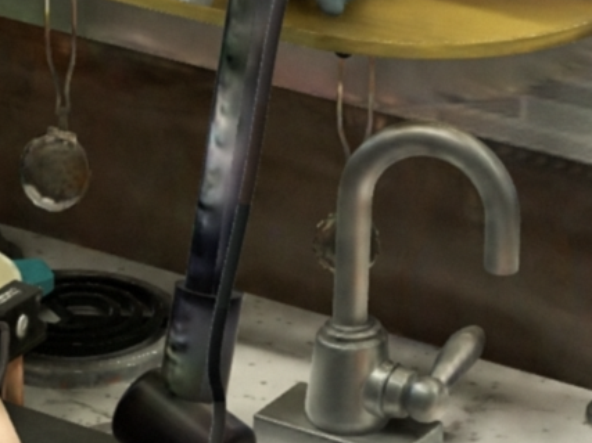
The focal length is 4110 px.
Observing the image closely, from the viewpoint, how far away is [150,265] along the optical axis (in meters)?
2.43

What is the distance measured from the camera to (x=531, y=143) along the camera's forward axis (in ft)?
7.30

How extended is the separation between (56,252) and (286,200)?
15.8cm

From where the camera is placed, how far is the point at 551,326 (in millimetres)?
2300

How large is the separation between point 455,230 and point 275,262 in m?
0.13

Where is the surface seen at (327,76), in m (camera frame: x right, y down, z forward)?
(0.018, -0.080, 2.281)

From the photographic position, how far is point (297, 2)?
2.15 metres

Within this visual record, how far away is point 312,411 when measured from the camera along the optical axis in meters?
2.20

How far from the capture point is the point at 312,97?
2.33 m

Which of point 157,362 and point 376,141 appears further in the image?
point 157,362

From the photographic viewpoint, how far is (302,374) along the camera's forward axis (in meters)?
2.30

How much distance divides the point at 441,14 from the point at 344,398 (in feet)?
0.70

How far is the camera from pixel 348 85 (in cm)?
227.6

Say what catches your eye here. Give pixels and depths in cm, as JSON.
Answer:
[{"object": "faucet", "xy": [315, 429], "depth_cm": 220.3}, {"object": "hanging utensil", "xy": [61, 155], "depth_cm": 236.1}, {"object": "tap spout", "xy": [388, 144], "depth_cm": 213.9}, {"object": "tap lever", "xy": [418, 404], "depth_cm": 217.8}]

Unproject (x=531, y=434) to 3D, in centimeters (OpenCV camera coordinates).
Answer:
(12.9, 11.6, 224.5)

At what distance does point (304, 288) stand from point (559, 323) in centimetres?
16.6

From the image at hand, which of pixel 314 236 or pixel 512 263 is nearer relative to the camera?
pixel 512 263
